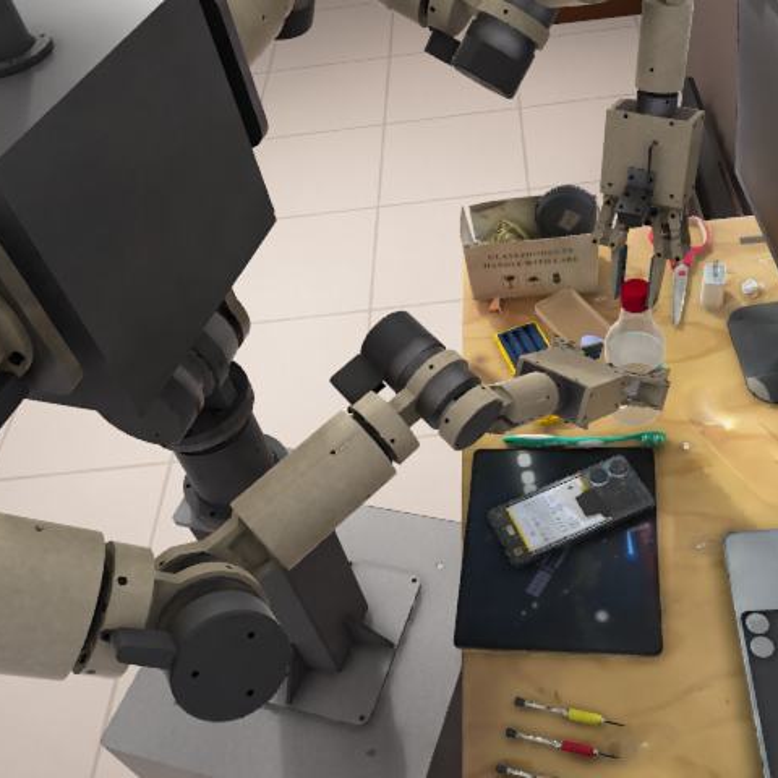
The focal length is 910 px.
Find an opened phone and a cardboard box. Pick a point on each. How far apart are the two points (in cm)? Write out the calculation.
Opened phone: at (545, 521), depth ≈ 101.3 cm
Cardboard box: at (485, 268), depth ≈ 124.4 cm
Difference in the image plane ≈ 31.8 cm
Depth difference = 124.4 − 101.3 = 23.1 cm
Straight-line distance = √(difference in the image plane² + depth difference²) = √(31.8² + 23.1²) = 39.3 cm
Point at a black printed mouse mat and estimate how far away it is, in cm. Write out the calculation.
Location: (571, 600)
Edge pixels: (461, 551), (658, 551)
Size in pixels = 658 − 461 = 197 px
Actual size ≈ 21.3 cm
Distance from the camera = focal length × actual size ÷ size in pixels = 910 × 21.3 ÷ 197 = 98.4 cm
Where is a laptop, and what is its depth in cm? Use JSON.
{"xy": [752, 568], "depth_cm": 93.9}
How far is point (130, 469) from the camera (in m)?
2.141
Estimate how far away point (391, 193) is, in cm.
275.8
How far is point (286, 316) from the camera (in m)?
2.438
